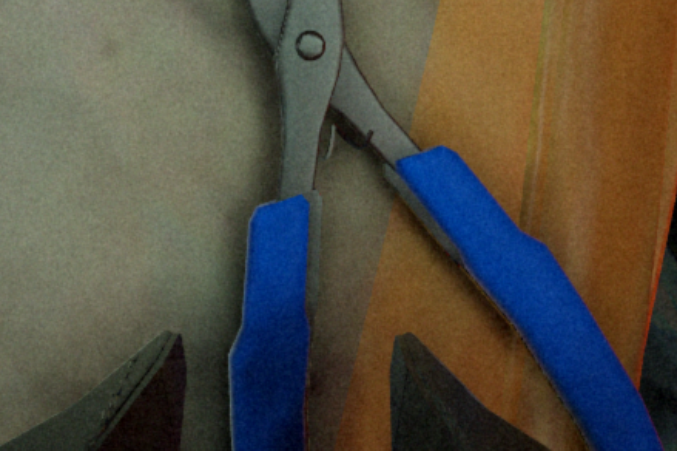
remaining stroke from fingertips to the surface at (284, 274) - 1.4 centimetres
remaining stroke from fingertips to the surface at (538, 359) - 1.0 centimetres
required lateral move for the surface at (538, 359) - right
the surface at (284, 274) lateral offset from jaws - left 0.1 centimetres
